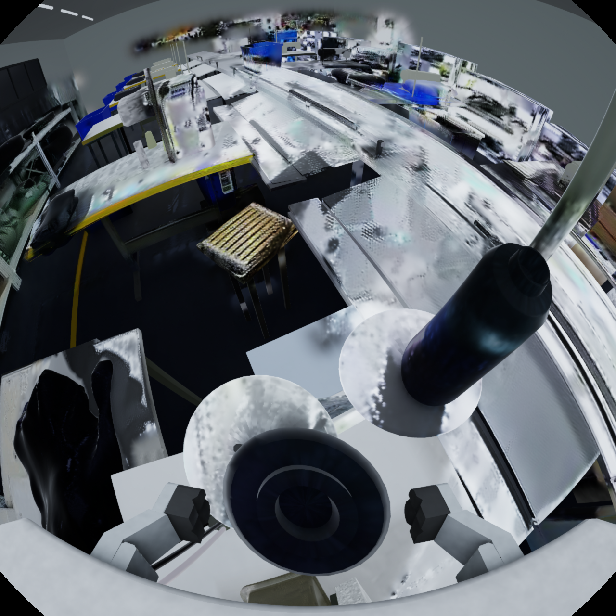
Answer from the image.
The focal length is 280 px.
- At what distance from the camera does pixel <247, 401> appear? I need it in centimetres. Return JSON.
- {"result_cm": 21}
- Is the dark cylinder located at <333, 493> nearer than 8cm to the camera or not? Return JSON.
- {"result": true}
- So how much further back is pixel <260, 406> than pixel <598, 185>, then? I need it in centimetres. Return JSON.
- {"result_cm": 11}
- Find the distance between pixel <529, 300> and the camera. I need it in centimetres. Return JSON.
- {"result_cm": 10}
- What's the as-the-crow-flies distance from the dark cylinder located at <333, 493> to pixel <404, 599>? I need it in centimetres. Return JSON.
- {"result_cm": 3}
- distance pixel <362, 335> and pixel <598, 185>
I need it in centimetres. Return JSON.
- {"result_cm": 22}
- Find the distance between pixel <451, 528> and the camera. I need it in centimetres. Return JSON.
- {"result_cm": 6}
- does pixel <404, 599> exceed 2cm in distance from the camera
Return JSON.
- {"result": true}
